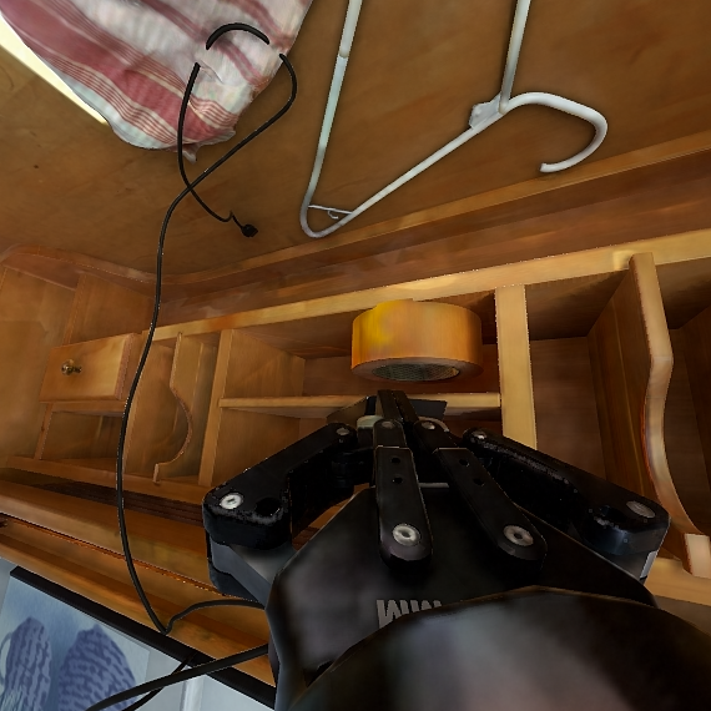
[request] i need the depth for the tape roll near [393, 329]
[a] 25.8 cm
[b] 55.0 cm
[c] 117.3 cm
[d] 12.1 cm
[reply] [a]
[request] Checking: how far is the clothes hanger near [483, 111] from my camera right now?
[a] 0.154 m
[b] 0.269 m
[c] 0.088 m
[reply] [b]
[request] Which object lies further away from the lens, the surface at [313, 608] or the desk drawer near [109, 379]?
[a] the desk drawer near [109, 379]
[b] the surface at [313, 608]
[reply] [a]
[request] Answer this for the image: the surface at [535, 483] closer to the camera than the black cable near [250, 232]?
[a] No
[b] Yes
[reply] [b]
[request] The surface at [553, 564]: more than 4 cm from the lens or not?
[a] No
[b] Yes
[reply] [b]
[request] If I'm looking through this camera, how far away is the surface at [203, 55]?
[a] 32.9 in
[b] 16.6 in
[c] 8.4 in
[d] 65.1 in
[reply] [c]
